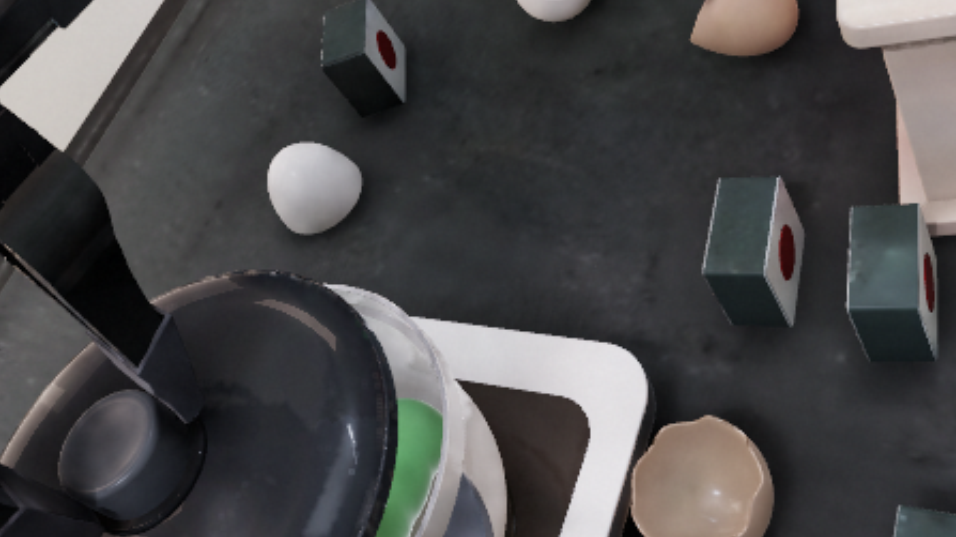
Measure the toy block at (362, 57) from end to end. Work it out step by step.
Real span ≈ 5.0 cm
Edge pixels: (342, 4), (382, 110)
Apparent span = sqrt((382 - 342)^2 + (110 - 4)^2) = 113 px
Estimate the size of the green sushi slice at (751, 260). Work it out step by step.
Real span ≈ 5.0 cm
Edge pixels: (744, 325), (762, 178)
Apparent span = sqrt((762 - 744)^2 + (325 - 178)^2) = 148 px
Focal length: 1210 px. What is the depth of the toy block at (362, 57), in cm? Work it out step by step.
Depth = focal length * real span / apparent span = 1210 * 5.0 / 113 = 53.5 cm
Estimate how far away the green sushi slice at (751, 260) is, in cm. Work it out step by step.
Depth = focal length * real span / apparent span = 1210 * 5.0 / 148 = 40.9 cm
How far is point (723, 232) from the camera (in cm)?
39.1
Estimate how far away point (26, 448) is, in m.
0.301
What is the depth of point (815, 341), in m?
0.396
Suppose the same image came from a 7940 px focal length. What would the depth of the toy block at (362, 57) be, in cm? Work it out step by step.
Depth = focal length * real span / apparent span = 7940 * 5.0 / 113 = 351.3 cm
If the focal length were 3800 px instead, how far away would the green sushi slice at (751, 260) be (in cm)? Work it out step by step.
Depth = focal length * real span / apparent span = 3800 * 5.0 / 148 = 128.4 cm
